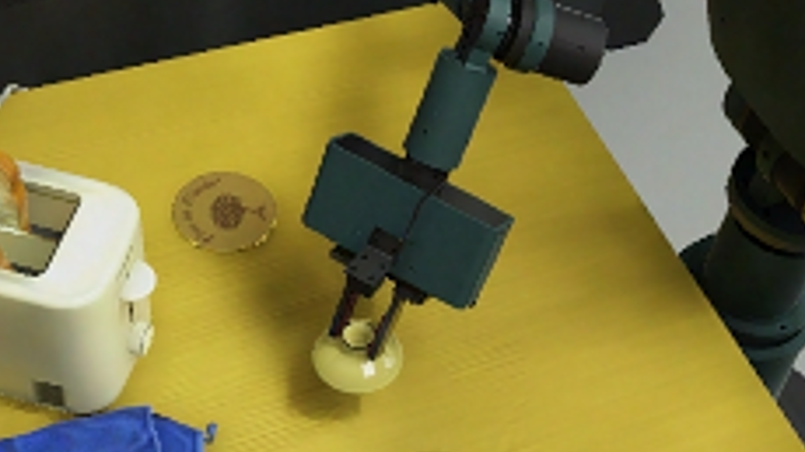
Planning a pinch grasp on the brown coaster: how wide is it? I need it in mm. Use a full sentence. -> The estimated width of the brown coaster is 97 mm.
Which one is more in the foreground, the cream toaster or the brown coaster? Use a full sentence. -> Of the two, the cream toaster and the brown coaster, the one nearest the camera is the cream toaster.
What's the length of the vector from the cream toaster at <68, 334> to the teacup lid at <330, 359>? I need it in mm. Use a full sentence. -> Taking depth into account, the cream toaster at <68, 334> and the teacup lid at <330, 359> are 208 mm apart.
